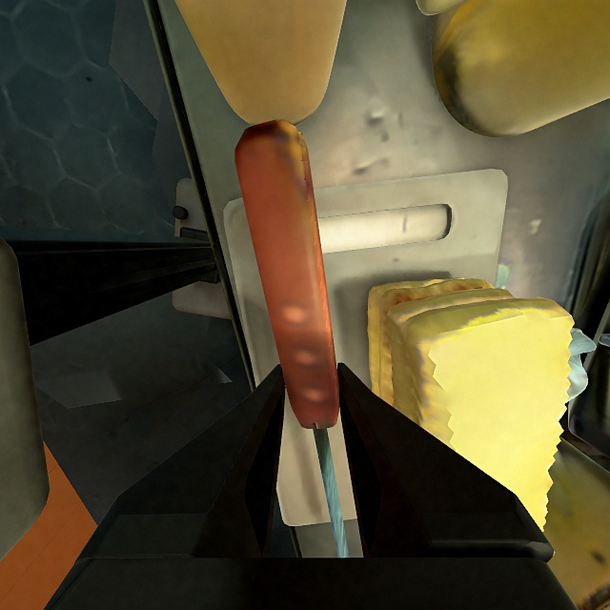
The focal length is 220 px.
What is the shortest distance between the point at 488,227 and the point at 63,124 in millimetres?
1379

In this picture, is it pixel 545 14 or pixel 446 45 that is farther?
pixel 446 45

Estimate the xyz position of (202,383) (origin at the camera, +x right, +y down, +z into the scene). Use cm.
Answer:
(-52.7, 40.5, 112.4)

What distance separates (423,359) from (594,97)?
0.153 metres

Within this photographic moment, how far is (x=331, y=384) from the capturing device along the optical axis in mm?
102

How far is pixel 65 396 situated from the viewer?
3.672 ft

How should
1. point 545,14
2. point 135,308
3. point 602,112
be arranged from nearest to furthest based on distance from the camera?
point 545,14 < point 602,112 < point 135,308

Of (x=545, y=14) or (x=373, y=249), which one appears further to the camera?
(x=373, y=249)

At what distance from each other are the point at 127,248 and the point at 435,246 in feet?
1.279

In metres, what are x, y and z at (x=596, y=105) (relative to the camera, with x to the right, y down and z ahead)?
(0.198, -0.136, 0.148)

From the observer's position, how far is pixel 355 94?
14.0cm

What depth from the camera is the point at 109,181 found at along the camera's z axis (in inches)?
34.37

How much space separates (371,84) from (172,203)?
3.296 feet

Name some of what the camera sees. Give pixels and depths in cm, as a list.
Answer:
- knife (295,323): 9.4 cm

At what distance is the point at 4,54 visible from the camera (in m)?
0.760

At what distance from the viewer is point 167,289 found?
416 millimetres

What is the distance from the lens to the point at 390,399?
0.500ft

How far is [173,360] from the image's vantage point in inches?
42.72
